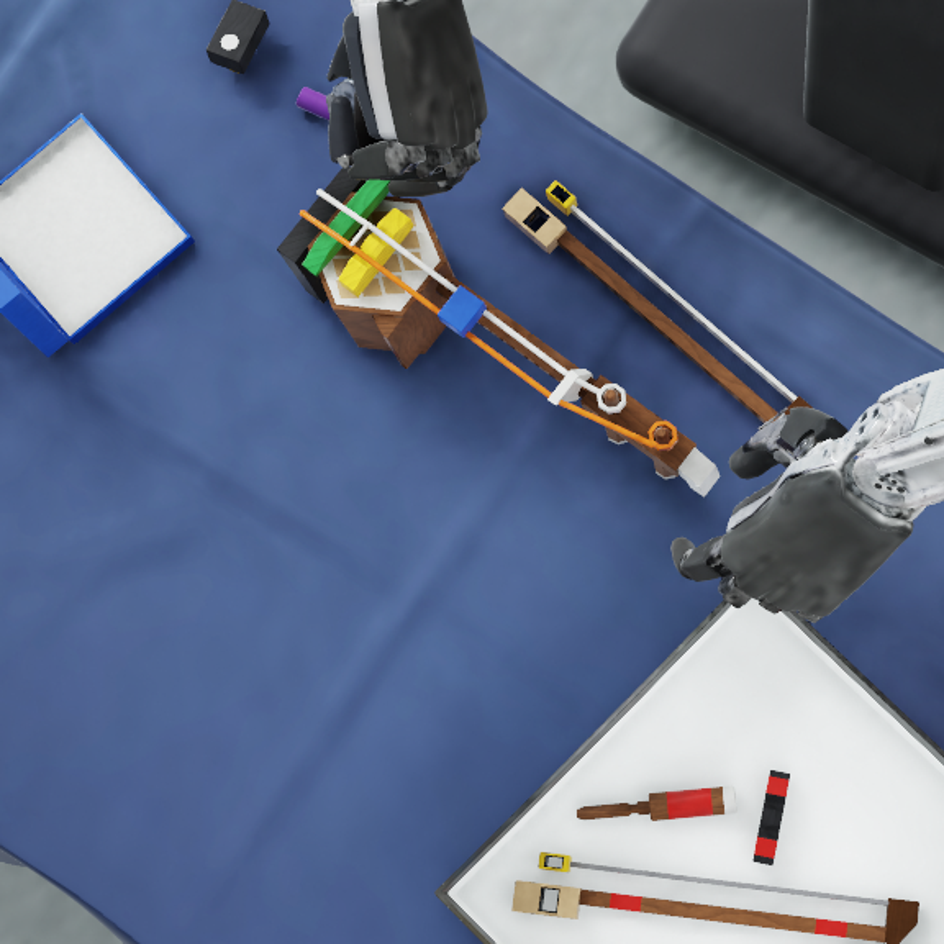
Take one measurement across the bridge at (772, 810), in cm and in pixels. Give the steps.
Physical size ≈ 5.4 cm
Edge pixels: (762, 863), (780, 772)
Size in pixels = sqrt((780 - 762)^2 + (863 - 772)^2) = 93 px
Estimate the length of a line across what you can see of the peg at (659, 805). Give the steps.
Physical size ≈ 9.4 cm
Edge pixels: (577, 813), (735, 799)
Size in pixels = sqrt((735 - 577)^2 + (813 - 799)^2) = 159 px
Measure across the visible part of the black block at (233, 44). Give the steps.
Physical size ≈ 4.3 cm
Edge pixels: (222, 67), (253, 6)
Size in pixels = sqrt((253 - 222)^2 + (67 - 6)^2) = 68 px
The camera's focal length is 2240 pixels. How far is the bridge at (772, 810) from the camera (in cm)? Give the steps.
Distance = focal length * physical size / size in pixels = 2240 * 5.4 / 93 = 130.1 cm
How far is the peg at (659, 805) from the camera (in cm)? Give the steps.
Distance = focal length * physical size / size in pixels = 2240 * 9.4 / 159 = 132.4 cm
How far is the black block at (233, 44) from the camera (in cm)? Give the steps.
Distance = focal length * physical size / size in pixels = 2240 * 4.3 / 68 = 141.6 cm
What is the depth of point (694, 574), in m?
1.21
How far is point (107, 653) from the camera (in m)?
1.37
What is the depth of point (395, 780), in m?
1.34
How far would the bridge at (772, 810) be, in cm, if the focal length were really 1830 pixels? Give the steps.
Distance = focal length * physical size / size in pixels = 1830 * 5.4 / 93 = 106.3 cm
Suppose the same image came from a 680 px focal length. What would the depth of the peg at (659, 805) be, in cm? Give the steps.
Distance = focal length * physical size / size in pixels = 680 * 9.4 / 159 = 40.2 cm
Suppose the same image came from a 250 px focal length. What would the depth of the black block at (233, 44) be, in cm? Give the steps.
Distance = focal length * physical size / size in pixels = 250 * 4.3 / 68 = 15.8 cm
